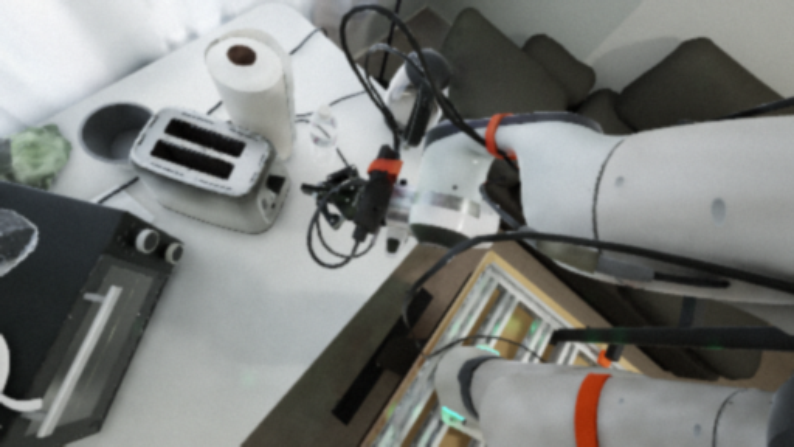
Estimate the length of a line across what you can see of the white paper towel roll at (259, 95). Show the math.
Real size ~ 12.3 cm
Edge pixels: (226, 110), (285, 84)
Size in pixels = sqrt((285 - 226)**2 + (110 - 84)**2) = 64 px
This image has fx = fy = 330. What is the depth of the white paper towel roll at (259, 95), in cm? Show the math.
Depth = focal length * real size / size in pixels = 330 * 12.3 / 64 = 63.4 cm
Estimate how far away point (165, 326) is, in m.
0.660
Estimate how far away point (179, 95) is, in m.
0.814
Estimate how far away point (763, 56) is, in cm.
135.2
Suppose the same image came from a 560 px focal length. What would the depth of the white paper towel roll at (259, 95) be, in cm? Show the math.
Depth = focal length * real size / size in pixels = 560 * 12.3 / 64 = 107.6 cm
